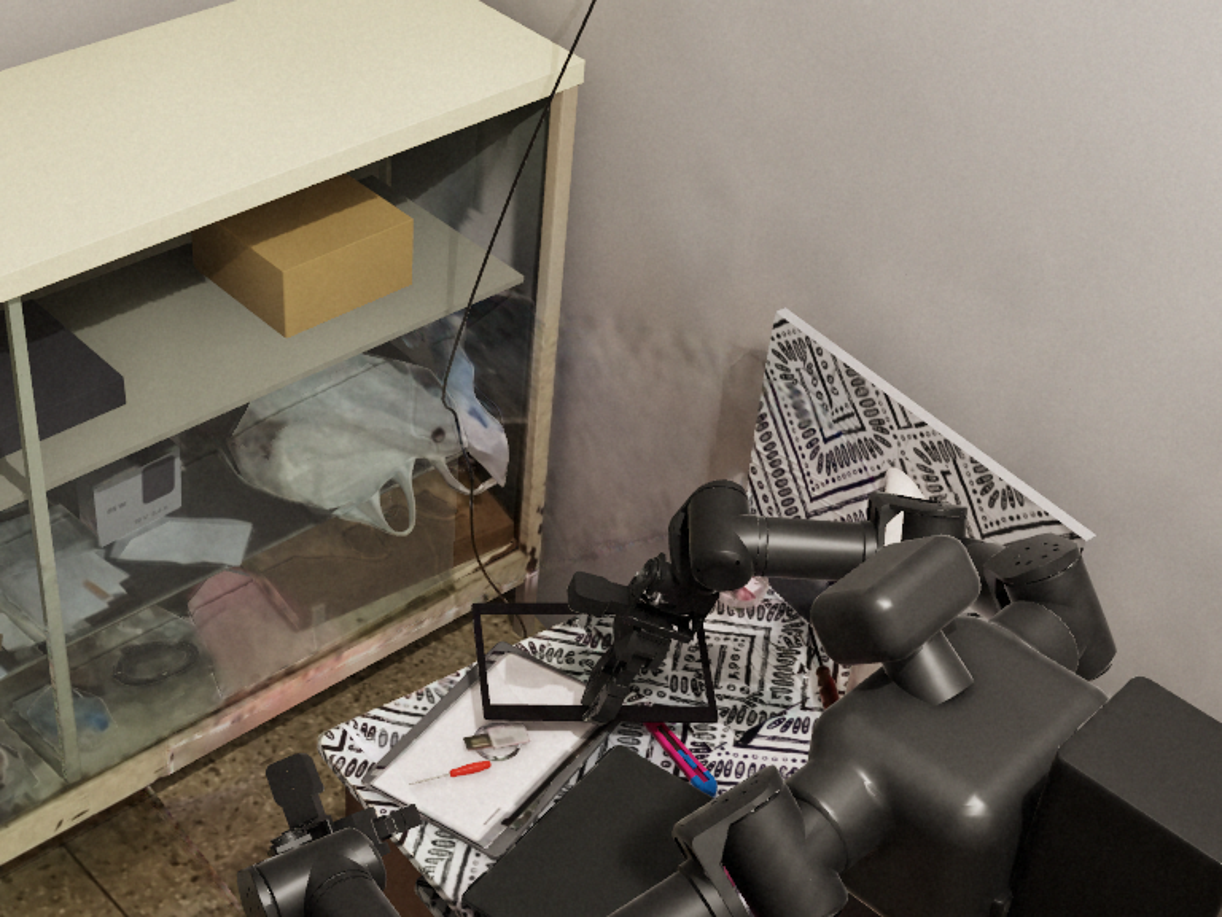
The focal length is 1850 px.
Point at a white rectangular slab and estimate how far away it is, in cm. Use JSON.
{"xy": [439, 799], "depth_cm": 239.5}
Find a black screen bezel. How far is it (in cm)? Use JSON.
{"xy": [508, 709], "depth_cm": 247.5}
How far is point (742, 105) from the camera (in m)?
2.625
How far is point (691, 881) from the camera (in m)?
1.655
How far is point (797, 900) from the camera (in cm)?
165.6
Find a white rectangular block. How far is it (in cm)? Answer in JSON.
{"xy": [484, 741], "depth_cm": 246.7}
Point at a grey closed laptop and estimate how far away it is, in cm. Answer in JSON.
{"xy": [560, 780], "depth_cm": 244.1}
